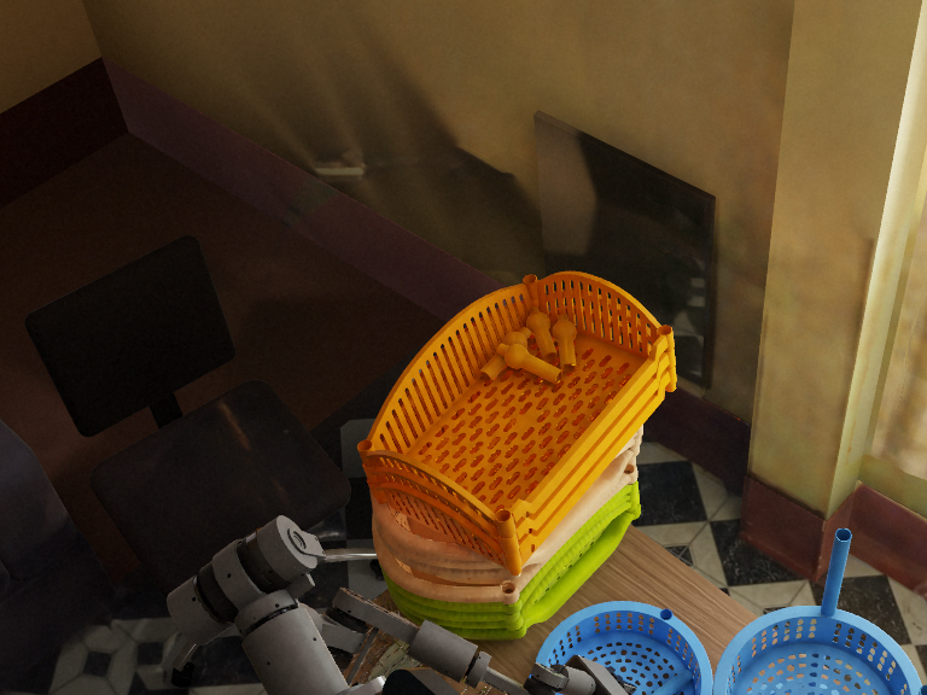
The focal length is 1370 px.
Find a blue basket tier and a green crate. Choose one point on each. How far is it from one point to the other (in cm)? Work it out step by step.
Blue basket tier: at (588, 635), depth ≈ 231.7 cm
Green crate: at (558, 567), depth ≈ 225.4 cm
Difference in the image plane ≈ 13.4 cm
Depth difference = 231.7 − 225.4 = 6.3 cm
Total distance = √(difference in the image plane² + depth difference²) = √(13.4² + 6.3²) = 14.8 cm
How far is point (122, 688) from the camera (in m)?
3.093
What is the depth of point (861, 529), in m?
3.151
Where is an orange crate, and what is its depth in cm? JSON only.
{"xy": [607, 346], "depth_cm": 224.9}
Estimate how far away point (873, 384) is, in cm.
277.2
